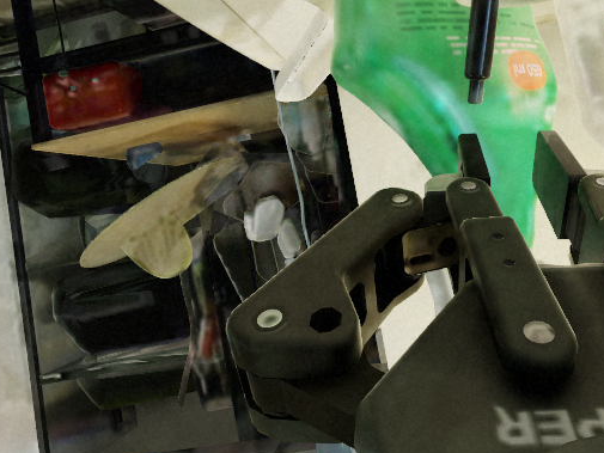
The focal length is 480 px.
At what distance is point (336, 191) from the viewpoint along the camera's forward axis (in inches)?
48.87

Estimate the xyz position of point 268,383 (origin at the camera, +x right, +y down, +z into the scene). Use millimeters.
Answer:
(-5, 27, 92)

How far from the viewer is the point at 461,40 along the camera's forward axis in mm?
185

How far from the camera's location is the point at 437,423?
0.231ft

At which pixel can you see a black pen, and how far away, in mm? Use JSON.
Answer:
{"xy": [482, 72], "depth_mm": 168}

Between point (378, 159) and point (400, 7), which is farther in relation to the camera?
point (378, 159)

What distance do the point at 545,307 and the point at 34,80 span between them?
3.816 feet

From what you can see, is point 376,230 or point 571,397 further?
point 376,230

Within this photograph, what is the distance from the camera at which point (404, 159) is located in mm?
614

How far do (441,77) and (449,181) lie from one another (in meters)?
0.070

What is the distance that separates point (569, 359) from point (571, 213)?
0.072 m

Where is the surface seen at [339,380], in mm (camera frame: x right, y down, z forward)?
(7, 27, 88)

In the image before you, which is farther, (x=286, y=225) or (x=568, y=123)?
(x=286, y=225)

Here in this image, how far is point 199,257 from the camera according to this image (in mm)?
1544

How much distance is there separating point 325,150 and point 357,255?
869 mm

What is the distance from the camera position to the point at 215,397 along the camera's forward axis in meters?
1.645

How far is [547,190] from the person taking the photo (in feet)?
0.470

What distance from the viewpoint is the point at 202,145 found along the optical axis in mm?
1246
